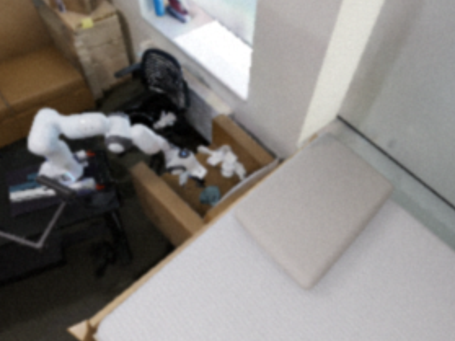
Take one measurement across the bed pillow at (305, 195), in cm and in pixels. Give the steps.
Real size ≈ 45.8 cm
Edges: (278, 168), (353, 242)
Apparent size = √((353 - 278)² + (242 - 168)²) = 105 px
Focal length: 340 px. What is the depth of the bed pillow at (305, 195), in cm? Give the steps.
Depth = focal length × real size / apparent size = 340 × 45.8 / 105 = 148.3 cm
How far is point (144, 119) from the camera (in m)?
2.575
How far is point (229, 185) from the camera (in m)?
2.408
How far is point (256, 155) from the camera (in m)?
2.291
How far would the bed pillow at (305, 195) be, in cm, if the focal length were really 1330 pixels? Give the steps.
Depth = focal length × real size / apparent size = 1330 × 45.8 / 105 = 580.1 cm
